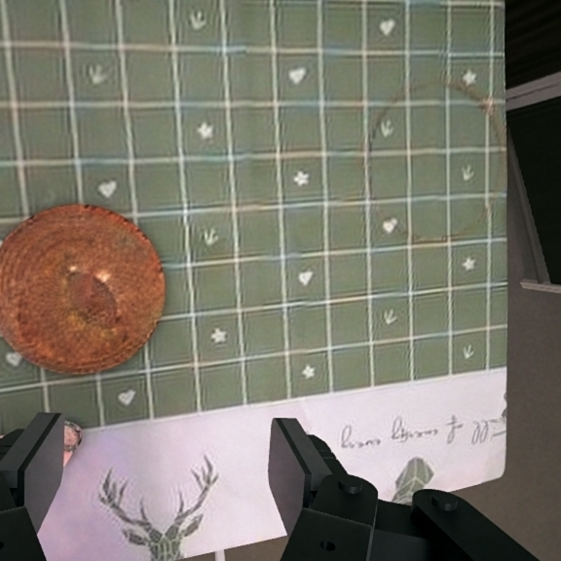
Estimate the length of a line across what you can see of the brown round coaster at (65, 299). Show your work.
True size ≈ 15.4 cm
Opposite edges: (76, 204), (76, 373)
Apparent size = 373 - 204 = 169 px
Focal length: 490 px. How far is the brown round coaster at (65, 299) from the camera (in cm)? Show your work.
Distance = focal length * true size / apparent size = 490 * 15.4 / 169 = 44.7 cm
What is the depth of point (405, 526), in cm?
10.1
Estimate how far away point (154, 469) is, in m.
0.482
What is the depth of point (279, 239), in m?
0.489
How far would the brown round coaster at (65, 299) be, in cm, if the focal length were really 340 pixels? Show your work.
Distance = focal length * true size / apparent size = 340 * 15.4 / 169 = 31.0 cm
